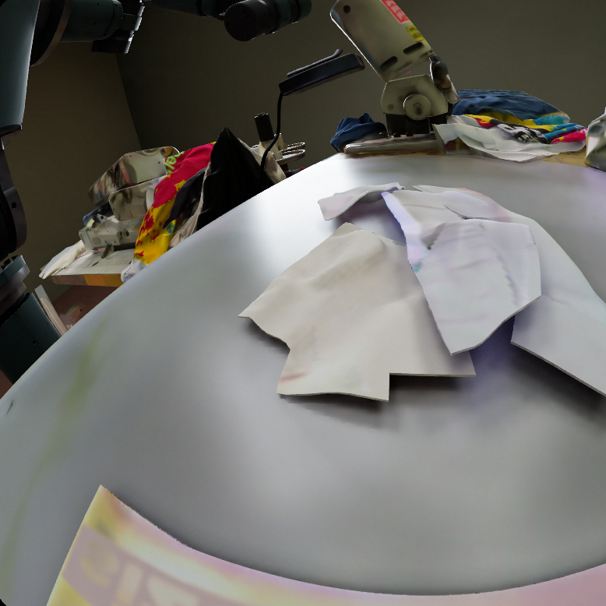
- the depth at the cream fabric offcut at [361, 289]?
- It's 9.9cm away.
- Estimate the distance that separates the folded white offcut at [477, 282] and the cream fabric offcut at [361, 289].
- They're about 4.2cm apart.
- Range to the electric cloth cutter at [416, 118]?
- 28.9cm.
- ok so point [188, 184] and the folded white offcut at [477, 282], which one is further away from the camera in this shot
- That's point [188, 184].
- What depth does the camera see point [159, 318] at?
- 12.3cm, roughly.
